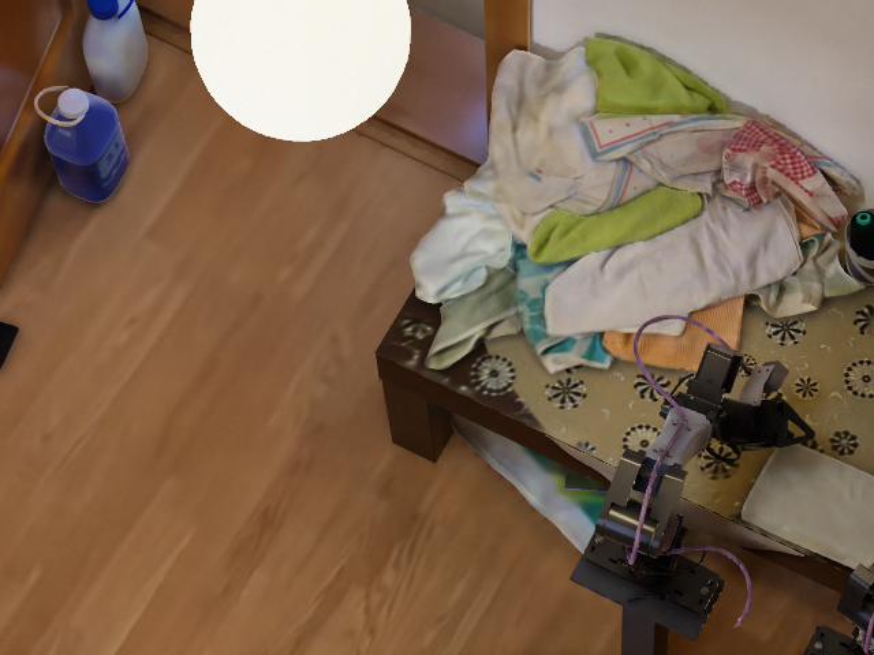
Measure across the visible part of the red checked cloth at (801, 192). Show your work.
Physical span ~ 22.0 cm
Edge pixels: (723, 149), (846, 217)
Span in the image = sqrt((846 - 723)**2 + (217 - 149)**2) = 141 px
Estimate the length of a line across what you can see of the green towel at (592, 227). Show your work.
Physical span ~ 28.8 cm
Edge pixels: (527, 243), (707, 201)
Span in the image = sqrt((707 - 527)**2 + (243 - 201)**2) = 185 px
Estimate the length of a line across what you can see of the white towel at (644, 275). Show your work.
Physical span ~ 41.6 cm
Edge pixels: (544, 314), (790, 220)
Span in the image = sqrt((790 - 544)**2 + (314 - 220)**2) = 263 px
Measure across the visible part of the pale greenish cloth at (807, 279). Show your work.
Physical span ~ 14.4 cm
Edge pixels: (762, 308), (838, 261)
Span in the image = sqrt((838 - 762)**2 + (308 - 261)**2) = 89 px
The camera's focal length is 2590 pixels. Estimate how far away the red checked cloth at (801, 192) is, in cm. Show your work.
Depth = focal length * physical span / span in the image = 2590 * 22.0 / 141 = 404.1 cm
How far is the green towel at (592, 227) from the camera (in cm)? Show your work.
Depth = focal length * physical span / span in the image = 2590 * 28.8 / 185 = 403.2 cm
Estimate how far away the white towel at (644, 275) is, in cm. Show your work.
Depth = focal length * physical span / span in the image = 2590 * 41.6 / 263 = 409.7 cm
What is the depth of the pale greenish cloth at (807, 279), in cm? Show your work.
Depth = focal length * physical span / span in the image = 2590 * 14.4 / 89 = 419.1 cm
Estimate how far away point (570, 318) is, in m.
4.009
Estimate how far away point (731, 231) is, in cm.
402.7
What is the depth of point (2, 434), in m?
4.525
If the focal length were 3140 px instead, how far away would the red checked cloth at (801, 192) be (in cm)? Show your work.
Depth = focal length * physical span / span in the image = 3140 * 22.0 / 141 = 489.9 cm
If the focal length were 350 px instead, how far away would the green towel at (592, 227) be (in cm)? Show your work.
Depth = focal length * physical span / span in the image = 350 * 28.8 / 185 = 54.5 cm
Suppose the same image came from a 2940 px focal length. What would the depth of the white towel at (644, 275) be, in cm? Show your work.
Depth = focal length * physical span / span in the image = 2940 * 41.6 / 263 = 465.0 cm
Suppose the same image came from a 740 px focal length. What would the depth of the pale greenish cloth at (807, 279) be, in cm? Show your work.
Depth = focal length * physical span / span in the image = 740 * 14.4 / 89 = 119.7 cm
